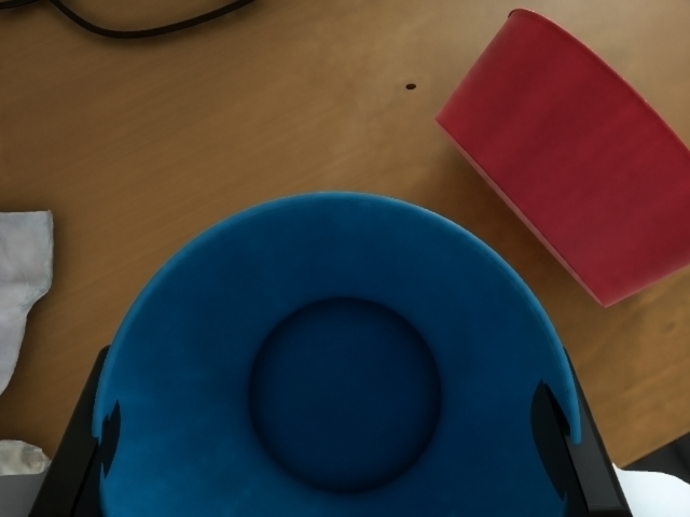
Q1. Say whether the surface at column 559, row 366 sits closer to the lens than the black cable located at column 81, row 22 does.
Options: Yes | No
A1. Yes

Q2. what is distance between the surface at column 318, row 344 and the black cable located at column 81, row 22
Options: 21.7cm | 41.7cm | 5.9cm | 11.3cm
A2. 21.7cm

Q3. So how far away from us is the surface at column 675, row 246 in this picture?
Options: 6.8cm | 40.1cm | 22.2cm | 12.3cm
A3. 22.2cm

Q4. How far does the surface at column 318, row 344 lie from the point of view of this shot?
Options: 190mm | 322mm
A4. 190mm

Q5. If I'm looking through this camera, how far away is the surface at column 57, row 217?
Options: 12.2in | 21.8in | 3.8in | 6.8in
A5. 12.2in

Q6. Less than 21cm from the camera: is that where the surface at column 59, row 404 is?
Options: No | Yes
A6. No

